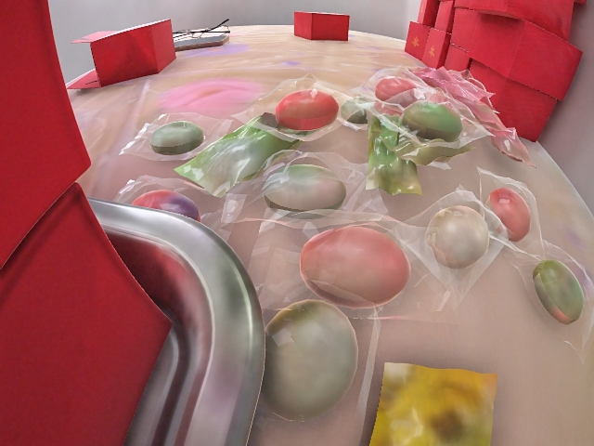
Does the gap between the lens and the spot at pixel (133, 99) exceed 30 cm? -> no
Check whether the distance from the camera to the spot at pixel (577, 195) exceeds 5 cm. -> yes
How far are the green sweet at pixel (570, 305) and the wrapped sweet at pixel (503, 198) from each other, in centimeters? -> about 4.5 cm
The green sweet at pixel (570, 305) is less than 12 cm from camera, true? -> yes
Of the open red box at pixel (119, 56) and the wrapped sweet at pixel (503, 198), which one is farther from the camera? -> the open red box
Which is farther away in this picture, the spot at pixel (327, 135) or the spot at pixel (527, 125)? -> the spot at pixel (527, 125)
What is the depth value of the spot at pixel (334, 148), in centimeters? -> about 12.0 cm
